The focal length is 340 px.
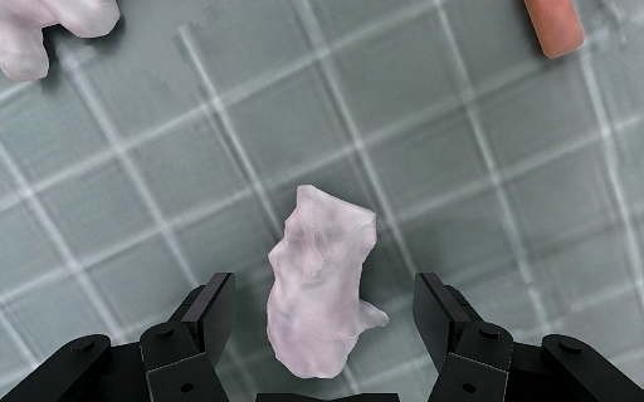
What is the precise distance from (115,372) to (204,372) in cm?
3.1

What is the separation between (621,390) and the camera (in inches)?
2.91

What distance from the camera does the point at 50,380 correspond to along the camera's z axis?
77mm

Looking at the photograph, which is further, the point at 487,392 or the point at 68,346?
the point at 68,346

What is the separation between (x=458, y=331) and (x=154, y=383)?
0.267ft

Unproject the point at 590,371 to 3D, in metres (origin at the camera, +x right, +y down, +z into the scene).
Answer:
(0.062, 0.040, 0.079)

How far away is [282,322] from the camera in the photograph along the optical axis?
0.138 meters

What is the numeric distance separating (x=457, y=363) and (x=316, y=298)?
0.067m

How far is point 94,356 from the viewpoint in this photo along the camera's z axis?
0.085 metres

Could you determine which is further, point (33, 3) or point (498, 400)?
point (33, 3)

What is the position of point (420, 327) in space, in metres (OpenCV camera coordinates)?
(0.038, 0.048, 0.130)

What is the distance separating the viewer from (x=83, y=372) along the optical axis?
0.079 metres

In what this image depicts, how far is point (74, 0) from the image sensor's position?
0.117 metres

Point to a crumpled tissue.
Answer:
(321, 344)

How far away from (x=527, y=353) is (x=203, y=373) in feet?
0.275

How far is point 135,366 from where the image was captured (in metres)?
0.088

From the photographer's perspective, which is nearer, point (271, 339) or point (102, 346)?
point (102, 346)

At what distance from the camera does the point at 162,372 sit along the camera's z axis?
0.072 meters
